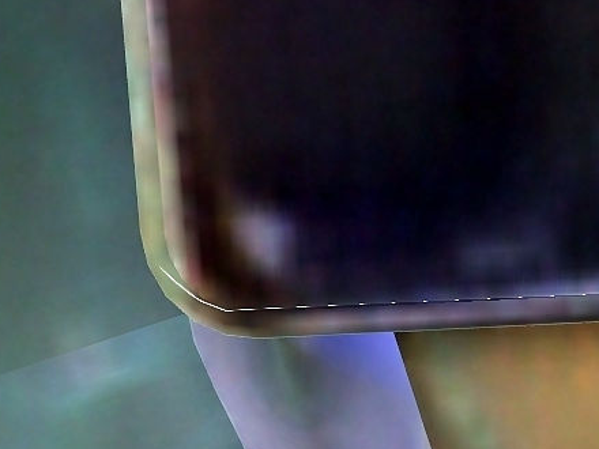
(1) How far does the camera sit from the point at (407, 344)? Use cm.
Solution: 12.4 centimetres
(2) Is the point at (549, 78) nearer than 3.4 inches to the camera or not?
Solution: no
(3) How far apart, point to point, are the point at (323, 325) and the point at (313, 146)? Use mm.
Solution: 14 millimetres
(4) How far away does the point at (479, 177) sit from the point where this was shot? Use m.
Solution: 0.114 metres
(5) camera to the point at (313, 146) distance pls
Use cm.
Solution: 11.6 centimetres
